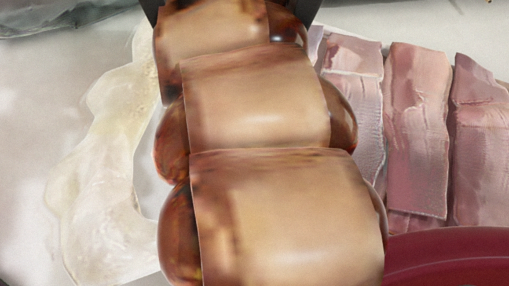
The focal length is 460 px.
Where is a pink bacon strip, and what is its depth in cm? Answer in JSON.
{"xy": [416, 89], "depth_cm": 31.6}
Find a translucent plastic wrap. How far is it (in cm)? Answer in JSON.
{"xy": [92, 243], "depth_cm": 23.9}
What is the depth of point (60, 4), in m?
0.387
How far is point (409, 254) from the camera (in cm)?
15.6
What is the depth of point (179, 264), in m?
0.084
